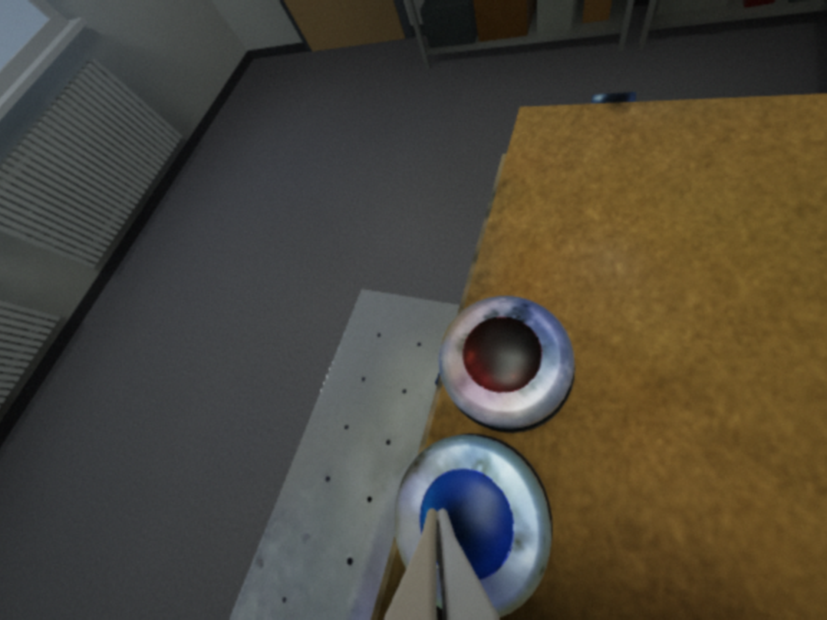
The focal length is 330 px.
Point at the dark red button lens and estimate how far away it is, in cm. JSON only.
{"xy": [504, 345], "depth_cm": 16.3}
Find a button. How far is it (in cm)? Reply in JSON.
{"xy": [526, 495], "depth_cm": 13.9}
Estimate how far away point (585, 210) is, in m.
0.221
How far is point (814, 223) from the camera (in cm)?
17.8
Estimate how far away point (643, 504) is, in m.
0.156
